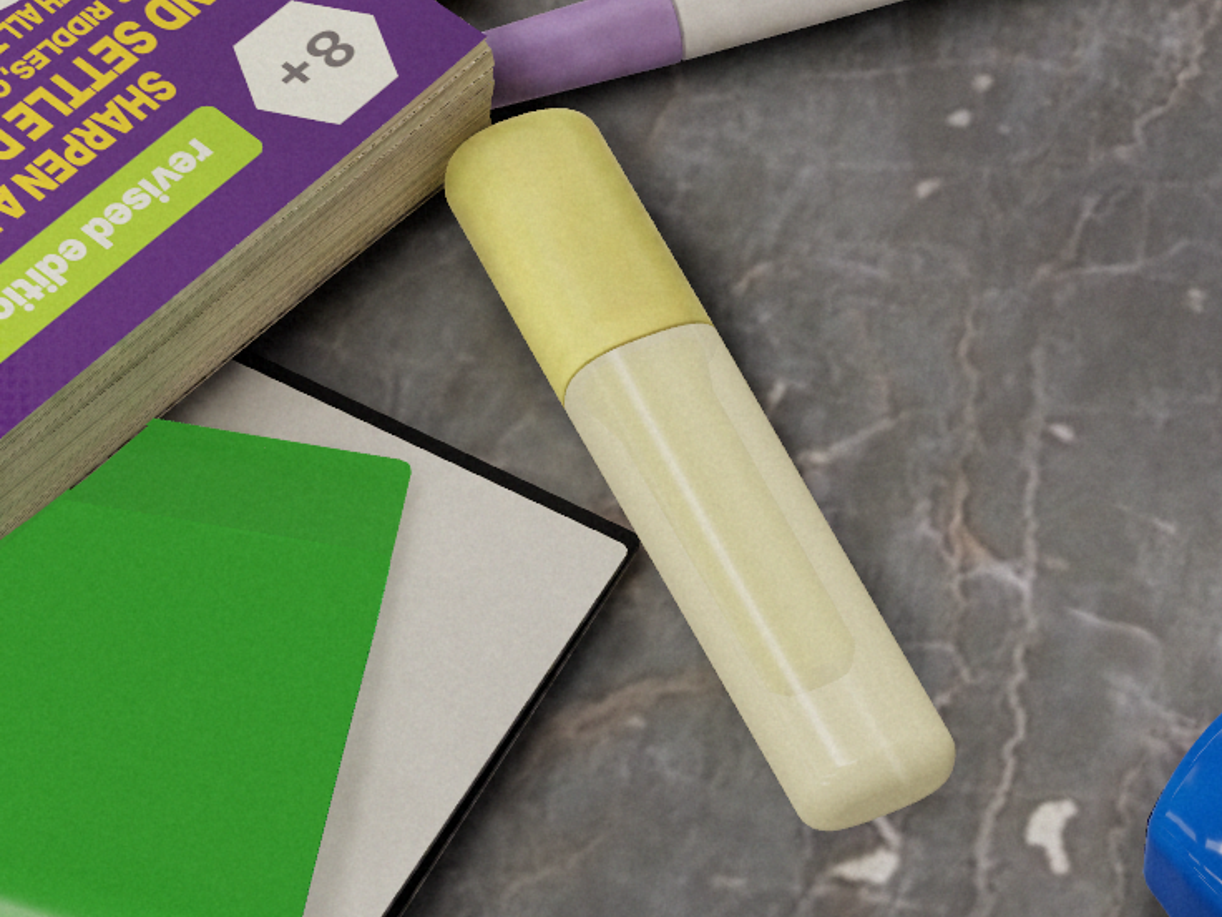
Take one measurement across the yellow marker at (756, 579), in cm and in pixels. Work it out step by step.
Physical size ~ 2.3 cm
Edges: (687, 620), (835, 535)
Size in pixels = sqrt((835 - 687)**2 + (620 - 535)**2) = 171 px
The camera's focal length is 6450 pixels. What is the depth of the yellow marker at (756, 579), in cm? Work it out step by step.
Distance = focal length * physical size / size in pixels = 6450 * 2.3 / 171 = 86.8 cm
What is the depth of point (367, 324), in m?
0.909
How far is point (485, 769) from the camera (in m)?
0.868
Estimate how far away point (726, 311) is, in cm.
91.3
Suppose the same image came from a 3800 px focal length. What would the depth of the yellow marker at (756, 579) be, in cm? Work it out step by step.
Distance = focal length * physical size / size in pixels = 3800 * 2.3 / 171 = 51.1 cm
